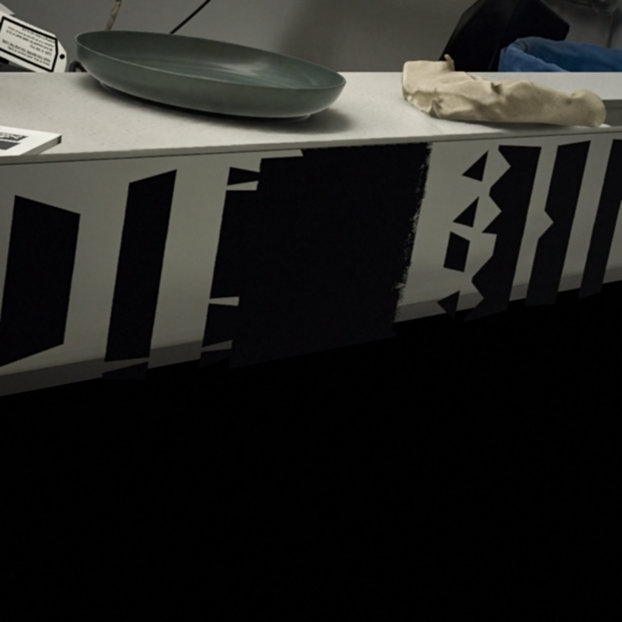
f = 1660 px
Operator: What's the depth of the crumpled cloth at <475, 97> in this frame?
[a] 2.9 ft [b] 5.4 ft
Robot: [b] 5.4 ft
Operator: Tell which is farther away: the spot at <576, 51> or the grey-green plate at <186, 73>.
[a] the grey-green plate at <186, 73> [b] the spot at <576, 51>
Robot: [b] the spot at <576, 51>
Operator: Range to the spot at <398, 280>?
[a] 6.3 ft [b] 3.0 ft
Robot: [b] 3.0 ft
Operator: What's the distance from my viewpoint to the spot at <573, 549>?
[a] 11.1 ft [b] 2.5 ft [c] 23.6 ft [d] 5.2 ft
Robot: [d] 5.2 ft
